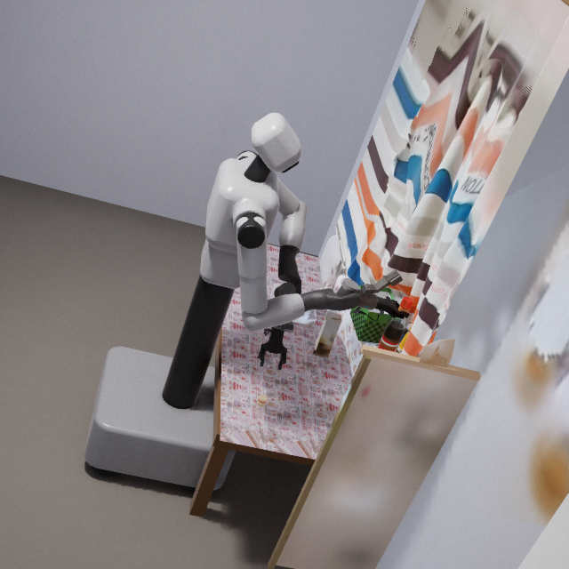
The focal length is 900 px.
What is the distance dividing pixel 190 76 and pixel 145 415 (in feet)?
6.597

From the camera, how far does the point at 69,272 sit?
423.2cm

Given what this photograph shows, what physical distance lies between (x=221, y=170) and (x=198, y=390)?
862 mm

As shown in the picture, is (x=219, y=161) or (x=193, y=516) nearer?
(x=193, y=516)

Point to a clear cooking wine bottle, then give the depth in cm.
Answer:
(326, 328), 337.4 cm

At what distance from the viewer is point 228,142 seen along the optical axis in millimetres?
4733

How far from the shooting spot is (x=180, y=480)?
10.644ft

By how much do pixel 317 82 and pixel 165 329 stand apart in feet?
4.925

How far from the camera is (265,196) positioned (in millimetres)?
2790

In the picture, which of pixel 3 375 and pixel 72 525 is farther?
pixel 3 375

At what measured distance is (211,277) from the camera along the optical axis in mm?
2960

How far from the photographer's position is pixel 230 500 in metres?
3.345

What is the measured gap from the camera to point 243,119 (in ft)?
15.311

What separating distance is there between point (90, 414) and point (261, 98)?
76.67 inches

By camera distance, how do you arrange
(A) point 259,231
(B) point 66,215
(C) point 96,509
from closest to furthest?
1. (A) point 259,231
2. (C) point 96,509
3. (B) point 66,215

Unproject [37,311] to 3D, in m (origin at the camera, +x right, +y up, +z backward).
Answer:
(-1.072, -0.118, -3.913)

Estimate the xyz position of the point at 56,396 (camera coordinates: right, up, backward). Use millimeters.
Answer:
(-889, -438, -3509)

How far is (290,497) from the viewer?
3454 mm
